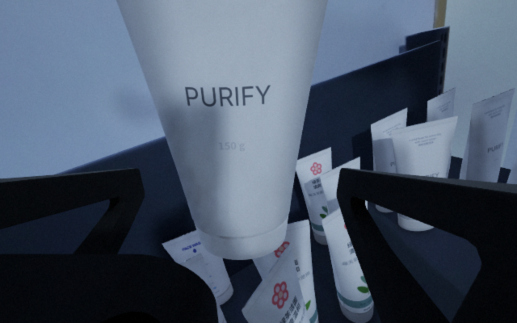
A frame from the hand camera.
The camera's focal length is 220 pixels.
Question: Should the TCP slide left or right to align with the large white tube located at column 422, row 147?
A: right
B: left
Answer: A

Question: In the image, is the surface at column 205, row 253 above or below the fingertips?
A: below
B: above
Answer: A

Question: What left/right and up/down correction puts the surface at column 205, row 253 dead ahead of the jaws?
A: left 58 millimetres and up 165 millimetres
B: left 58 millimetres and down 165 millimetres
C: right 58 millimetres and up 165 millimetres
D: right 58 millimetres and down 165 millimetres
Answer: B

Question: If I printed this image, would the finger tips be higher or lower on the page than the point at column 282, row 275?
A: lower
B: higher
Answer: B

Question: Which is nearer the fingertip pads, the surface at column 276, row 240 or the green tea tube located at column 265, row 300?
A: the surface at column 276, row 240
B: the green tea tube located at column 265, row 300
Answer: A

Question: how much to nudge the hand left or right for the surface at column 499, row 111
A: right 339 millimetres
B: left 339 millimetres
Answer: A

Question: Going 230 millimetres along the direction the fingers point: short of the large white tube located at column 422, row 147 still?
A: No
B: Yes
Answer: A

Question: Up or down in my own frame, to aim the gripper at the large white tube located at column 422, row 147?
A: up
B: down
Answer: B

